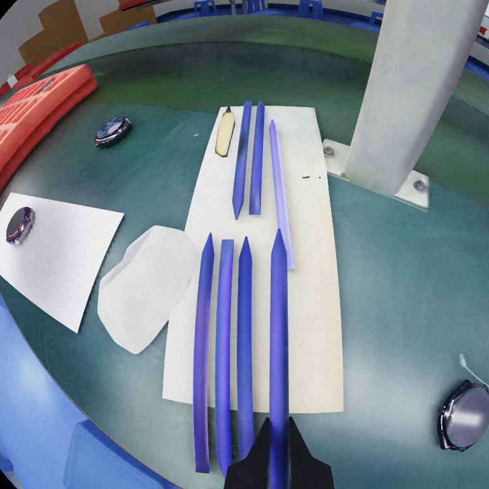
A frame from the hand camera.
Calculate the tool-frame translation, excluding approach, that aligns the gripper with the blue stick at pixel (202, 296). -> 4.5 cm to the left / 4.1 cm up.
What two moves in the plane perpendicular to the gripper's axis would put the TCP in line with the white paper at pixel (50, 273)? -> 20.0 cm to the left / 4.5 cm up.
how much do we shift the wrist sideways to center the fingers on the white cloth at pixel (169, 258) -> 7.1 cm to the left.
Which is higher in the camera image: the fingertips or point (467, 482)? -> The fingertips.
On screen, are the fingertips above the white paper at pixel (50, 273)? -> No.
